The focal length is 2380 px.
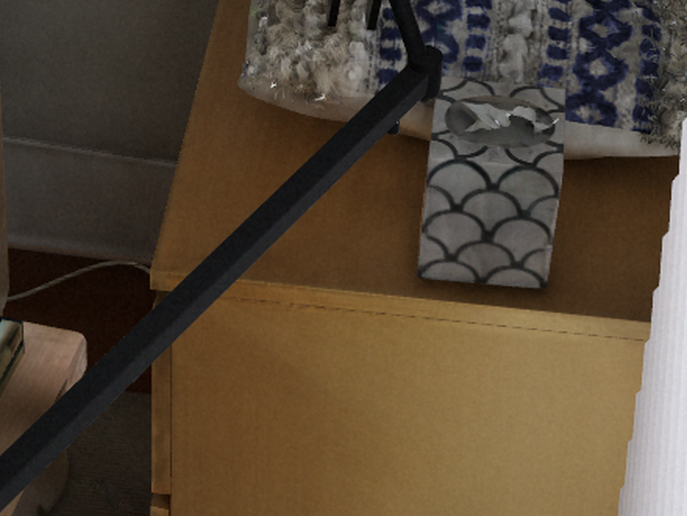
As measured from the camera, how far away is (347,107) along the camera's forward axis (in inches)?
80.76

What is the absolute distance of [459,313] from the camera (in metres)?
1.975

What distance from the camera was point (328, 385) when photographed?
2.039m

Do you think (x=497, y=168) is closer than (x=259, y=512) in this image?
Yes

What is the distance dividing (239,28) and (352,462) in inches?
17.31

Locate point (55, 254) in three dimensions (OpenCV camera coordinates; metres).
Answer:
(-0.378, -0.005, 3.134)

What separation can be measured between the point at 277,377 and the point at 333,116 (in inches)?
9.15

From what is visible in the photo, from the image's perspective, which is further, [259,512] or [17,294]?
[17,294]

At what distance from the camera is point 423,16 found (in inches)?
81.53

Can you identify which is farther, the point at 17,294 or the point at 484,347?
the point at 17,294

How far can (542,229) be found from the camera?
1938 millimetres

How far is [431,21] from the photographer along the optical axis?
206.8 cm

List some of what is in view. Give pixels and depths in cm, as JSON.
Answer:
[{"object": "white tissue", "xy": [478, 114], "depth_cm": 190.9}]

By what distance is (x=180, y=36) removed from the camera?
292.0cm

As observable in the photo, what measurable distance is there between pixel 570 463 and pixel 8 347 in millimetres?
520

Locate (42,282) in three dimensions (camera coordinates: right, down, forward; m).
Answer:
(-0.390, 0.031, 3.095)

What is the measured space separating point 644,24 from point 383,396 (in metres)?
0.402

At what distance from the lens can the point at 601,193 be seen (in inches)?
82.21
